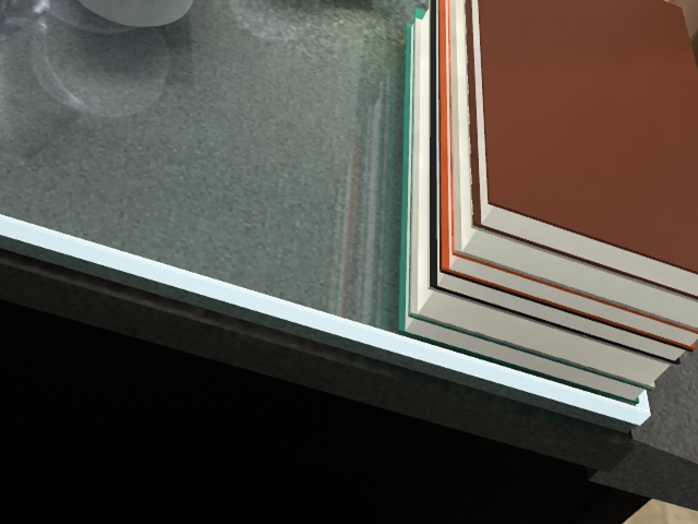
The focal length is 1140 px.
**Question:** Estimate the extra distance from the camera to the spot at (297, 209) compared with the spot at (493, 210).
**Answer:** about 70 mm

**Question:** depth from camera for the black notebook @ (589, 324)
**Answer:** about 353 mm

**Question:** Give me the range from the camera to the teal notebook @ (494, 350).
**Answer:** about 364 mm

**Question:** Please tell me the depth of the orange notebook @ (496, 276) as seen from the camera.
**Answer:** about 339 mm

